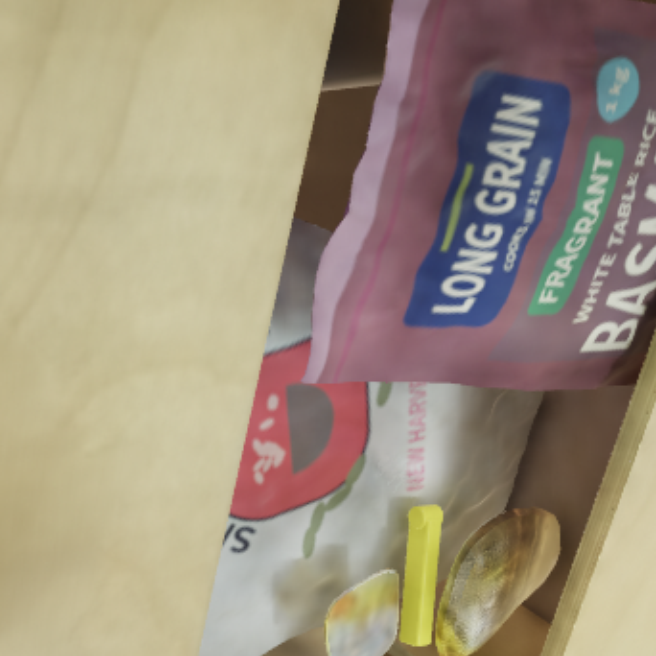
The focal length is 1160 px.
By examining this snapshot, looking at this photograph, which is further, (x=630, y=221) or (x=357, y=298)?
(x=630, y=221)

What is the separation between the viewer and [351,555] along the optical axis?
1.735 feet

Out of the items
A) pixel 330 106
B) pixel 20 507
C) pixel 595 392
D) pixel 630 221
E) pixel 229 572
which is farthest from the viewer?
pixel 330 106

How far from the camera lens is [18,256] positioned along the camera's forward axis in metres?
0.218

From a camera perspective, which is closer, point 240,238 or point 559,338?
point 240,238

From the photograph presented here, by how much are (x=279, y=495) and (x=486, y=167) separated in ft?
0.604

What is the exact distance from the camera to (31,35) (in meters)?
0.203

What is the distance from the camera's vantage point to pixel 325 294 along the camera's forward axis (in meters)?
0.356

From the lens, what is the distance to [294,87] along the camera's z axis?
0.816 ft

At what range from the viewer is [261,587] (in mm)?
504

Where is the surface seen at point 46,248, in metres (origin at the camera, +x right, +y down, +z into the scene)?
(-0.052, -0.015, 0.222)

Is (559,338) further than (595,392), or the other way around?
(595,392)

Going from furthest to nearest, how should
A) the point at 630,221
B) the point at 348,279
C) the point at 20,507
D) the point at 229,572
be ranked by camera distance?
the point at 229,572
the point at 630,221
the point at 348,279
the point at 20,507

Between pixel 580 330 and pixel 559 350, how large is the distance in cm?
1.0

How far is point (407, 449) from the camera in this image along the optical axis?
0.513 metres

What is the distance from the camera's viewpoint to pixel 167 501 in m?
0.272

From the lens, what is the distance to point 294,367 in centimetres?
45.8

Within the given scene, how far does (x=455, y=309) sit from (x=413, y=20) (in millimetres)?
99

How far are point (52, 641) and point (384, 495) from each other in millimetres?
273

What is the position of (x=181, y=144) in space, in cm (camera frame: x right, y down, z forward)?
(-2.9, -3.6, 23.4)

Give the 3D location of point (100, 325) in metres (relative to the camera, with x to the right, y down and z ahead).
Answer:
(-0.046, 0.000, 0.237)

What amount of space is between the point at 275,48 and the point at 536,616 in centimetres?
42.1

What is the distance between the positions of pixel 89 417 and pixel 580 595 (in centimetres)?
28.3
